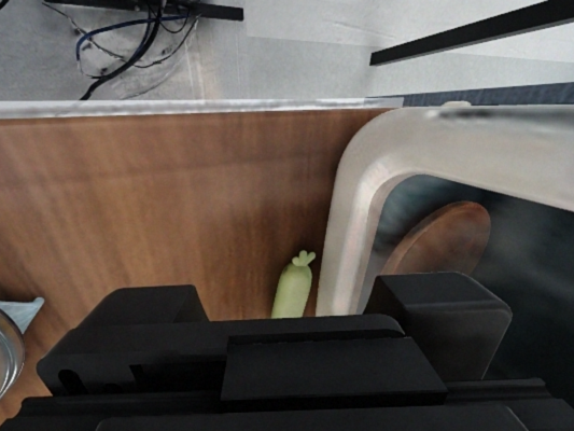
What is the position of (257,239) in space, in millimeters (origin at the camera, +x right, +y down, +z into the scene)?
(-19, 15, 130)

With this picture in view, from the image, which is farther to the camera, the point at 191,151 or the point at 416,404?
the point at 191,151

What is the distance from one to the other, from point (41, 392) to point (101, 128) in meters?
0.151

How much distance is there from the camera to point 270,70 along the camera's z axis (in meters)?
0.709

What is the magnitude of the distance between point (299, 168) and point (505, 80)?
5.499ft

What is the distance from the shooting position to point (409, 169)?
0.093m

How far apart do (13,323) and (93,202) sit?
6.2cm

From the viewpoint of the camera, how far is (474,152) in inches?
2.78

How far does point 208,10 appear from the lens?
0.566 m

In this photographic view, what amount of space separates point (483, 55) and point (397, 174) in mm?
1470

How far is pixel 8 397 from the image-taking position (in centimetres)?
10.1

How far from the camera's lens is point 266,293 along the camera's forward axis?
152 mm

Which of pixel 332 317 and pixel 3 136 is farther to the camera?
pixel 3 136

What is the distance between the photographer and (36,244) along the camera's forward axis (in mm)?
82

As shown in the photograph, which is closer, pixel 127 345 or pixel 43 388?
pixel 127 345

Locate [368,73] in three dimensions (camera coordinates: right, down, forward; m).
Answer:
(0.299, -0.541, 0.870)

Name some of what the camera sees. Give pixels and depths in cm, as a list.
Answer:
- spoon [288, 289]: 14.0 cm
- light blue folded cloth [22, 320]: 8.5 cm

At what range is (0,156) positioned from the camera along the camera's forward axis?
0.221ft
